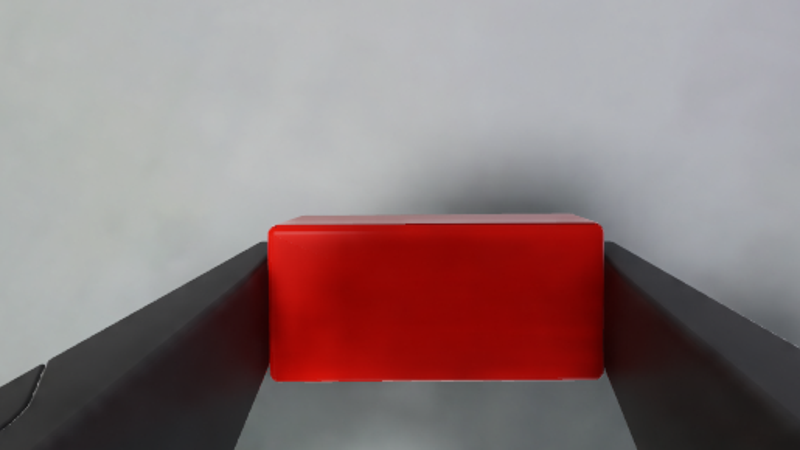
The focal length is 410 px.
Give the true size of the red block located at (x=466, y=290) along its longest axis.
approx. 5.5 centimetres
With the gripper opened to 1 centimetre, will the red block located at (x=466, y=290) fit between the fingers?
nope
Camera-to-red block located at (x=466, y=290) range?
approx. 6.6 centimetres
